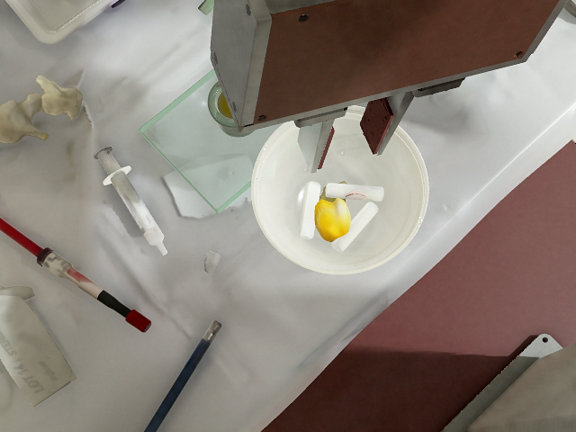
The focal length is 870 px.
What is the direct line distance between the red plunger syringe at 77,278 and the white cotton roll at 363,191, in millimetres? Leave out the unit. 197
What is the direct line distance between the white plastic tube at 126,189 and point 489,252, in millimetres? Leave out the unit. 580
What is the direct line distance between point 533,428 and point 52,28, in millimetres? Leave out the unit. 460
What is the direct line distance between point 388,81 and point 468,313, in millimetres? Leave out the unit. 678
